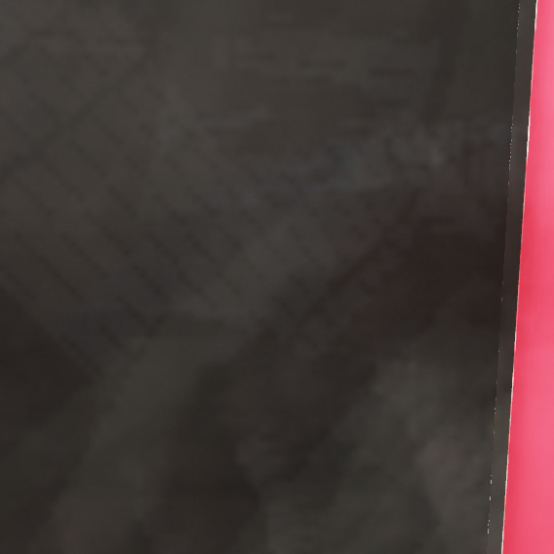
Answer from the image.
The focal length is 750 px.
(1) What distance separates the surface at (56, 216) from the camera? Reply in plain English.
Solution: Approximately 78 mm.
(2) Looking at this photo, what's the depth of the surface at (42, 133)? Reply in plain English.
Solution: 76 mm or so.
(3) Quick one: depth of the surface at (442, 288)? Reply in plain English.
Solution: The depth is 84 mm.
